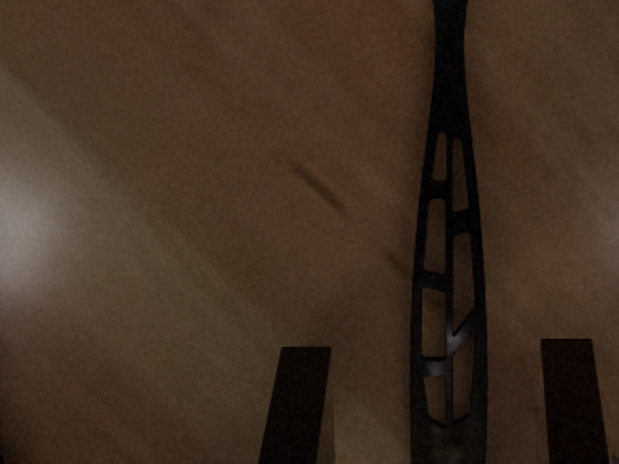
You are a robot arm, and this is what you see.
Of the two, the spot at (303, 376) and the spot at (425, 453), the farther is the spot at (425, 453).
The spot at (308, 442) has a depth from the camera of 17 centimeters.
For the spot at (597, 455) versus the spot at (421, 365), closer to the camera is the spot at (597, 455).
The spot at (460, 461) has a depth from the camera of 24 centimeters.
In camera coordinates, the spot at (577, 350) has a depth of 18 centimeters.
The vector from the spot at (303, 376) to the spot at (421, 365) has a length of 6 centimeters.
